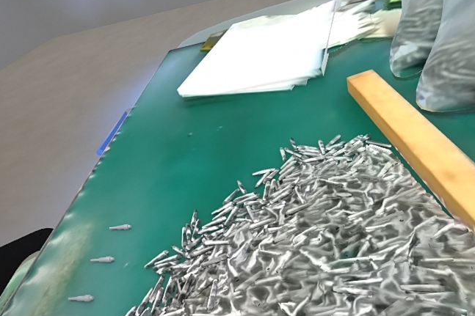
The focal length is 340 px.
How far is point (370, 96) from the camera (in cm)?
41.0
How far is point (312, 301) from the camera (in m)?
0.245
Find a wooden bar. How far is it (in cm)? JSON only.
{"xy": [453, 174], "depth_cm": 28.6}
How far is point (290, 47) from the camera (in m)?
0.612
